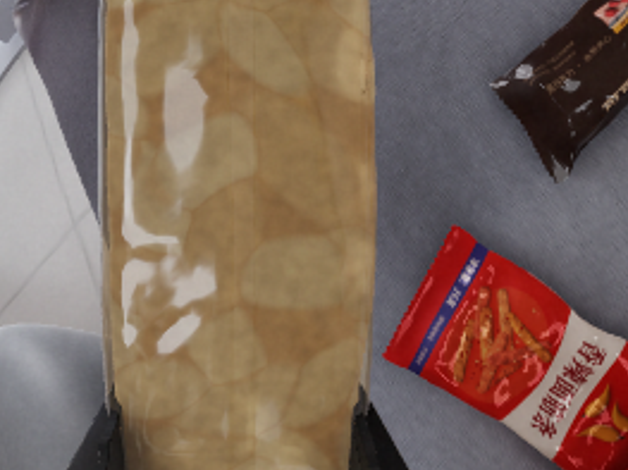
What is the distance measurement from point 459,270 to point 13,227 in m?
1.012

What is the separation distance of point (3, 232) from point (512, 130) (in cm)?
106.0

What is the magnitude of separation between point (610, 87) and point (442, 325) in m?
0.118

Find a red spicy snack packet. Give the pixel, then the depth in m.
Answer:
[559, 409], 0.189 m

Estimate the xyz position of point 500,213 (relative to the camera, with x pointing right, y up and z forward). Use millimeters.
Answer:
(78, 8, 223)

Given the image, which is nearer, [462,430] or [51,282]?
[462,430]

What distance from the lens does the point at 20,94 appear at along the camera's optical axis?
43.90 inches

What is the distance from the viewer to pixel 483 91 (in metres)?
0.238

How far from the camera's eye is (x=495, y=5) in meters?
0.244

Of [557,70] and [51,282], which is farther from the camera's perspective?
[51,282]

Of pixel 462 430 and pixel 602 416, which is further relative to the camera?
pixel 462 430

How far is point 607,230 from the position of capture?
0.200 meters

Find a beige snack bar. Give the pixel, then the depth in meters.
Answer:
[256,237], 0.071 meters

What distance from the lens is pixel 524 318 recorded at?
0.201 m

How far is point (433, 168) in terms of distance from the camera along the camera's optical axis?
0.242 metres

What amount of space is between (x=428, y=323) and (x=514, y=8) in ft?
0.499

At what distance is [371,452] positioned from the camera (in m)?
0.069

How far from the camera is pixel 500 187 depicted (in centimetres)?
22.6

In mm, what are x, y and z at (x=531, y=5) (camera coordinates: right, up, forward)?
(106, 106, 235)
